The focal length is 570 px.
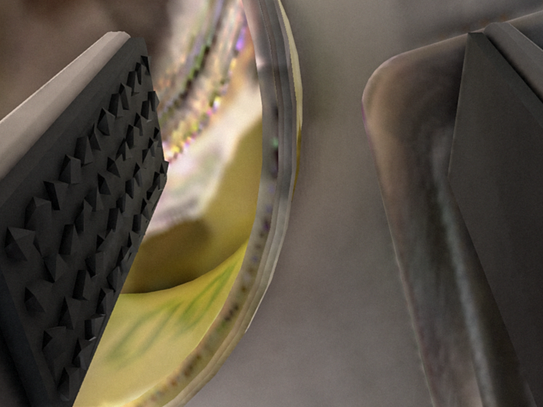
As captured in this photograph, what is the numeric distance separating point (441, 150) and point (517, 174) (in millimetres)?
46

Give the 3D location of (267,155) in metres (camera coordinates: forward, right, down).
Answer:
(0.074, -0.001, -0.006)

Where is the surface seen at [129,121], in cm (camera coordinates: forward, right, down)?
(7.9, -1.9, -1.1)

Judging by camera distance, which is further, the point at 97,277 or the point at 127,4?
the point at 127,4

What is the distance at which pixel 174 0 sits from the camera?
11.0 centimetres

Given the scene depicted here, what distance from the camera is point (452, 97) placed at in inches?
4.09

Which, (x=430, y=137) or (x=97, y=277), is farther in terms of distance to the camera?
(x=430, y=137)

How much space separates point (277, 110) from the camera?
0.072 metres

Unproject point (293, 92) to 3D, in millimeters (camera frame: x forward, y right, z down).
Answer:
(71, 3, -14)

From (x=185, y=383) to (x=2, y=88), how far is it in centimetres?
8.1

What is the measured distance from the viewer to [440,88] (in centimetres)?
10.4

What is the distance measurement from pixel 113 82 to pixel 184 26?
0.043m

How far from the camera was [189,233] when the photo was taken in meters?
0.123

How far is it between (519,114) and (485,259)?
2.1cm

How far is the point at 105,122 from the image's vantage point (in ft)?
0.221

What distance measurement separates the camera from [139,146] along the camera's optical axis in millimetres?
83

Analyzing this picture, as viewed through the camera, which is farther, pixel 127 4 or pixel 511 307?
pixel 127 4

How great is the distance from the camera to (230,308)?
0.080 m

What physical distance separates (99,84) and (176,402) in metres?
0.046

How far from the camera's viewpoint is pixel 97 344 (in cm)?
6.7

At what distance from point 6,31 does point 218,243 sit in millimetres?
63
